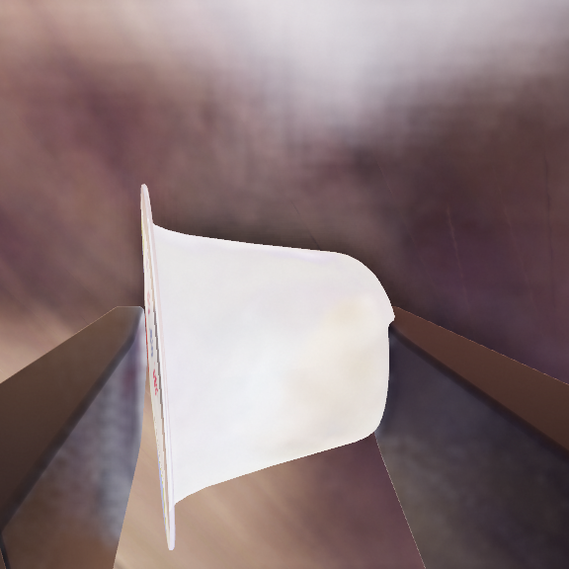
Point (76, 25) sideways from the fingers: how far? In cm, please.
2.6 centimetres to the left
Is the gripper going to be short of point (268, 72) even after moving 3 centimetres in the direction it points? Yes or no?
No
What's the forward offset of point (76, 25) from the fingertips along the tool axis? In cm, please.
Approx. 2.4 centimetres
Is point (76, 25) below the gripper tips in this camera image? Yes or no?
No
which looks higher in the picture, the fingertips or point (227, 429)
The fingertips
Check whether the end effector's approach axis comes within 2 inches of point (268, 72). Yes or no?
Yes
